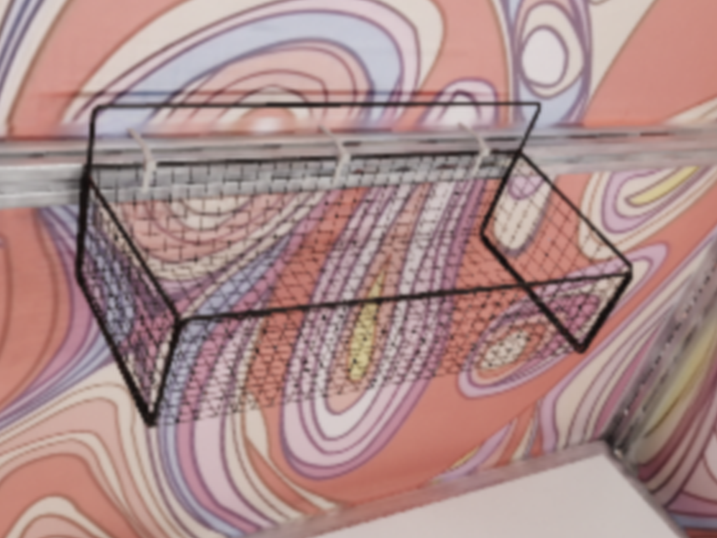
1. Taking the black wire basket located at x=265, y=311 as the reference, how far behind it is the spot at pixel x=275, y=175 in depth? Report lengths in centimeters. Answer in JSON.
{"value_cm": 16.2}
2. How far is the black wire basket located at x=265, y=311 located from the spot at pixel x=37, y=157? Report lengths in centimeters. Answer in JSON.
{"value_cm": 18.8}
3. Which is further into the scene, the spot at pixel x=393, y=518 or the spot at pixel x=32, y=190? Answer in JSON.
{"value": "spot at pixel x=393, y=518"}
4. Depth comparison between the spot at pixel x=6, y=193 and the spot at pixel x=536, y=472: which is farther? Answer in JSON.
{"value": "spot at pixel x=536, y=472"}
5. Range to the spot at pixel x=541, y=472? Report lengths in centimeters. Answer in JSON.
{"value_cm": 117.9}
